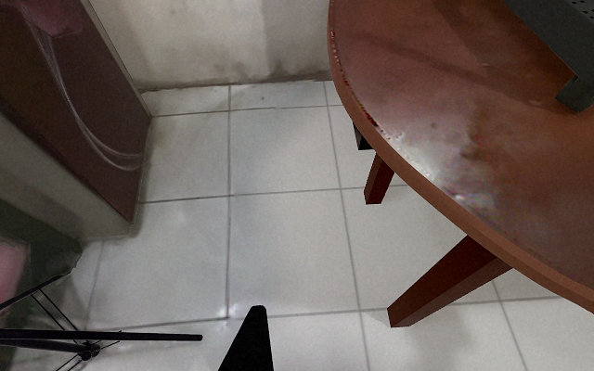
the spot at (51, 280)–the black tripod stand seen at (83, 350) distance - 0.174 m
Distance (the spot at (586, 34), the spot at (548, 17)) - 0.038 m
depth to the spot at (248, 365) - 0.083 m
the spot at (548, 17) distance to camera - 0.270 m
depth to the black tripod stand seen at (83, 350) - 0.711 m
distance between the spot at (248, 365) and the spot at (587, 68) - 0.316 m
lens-to-spot at (51, 280) distance - 0.745 m
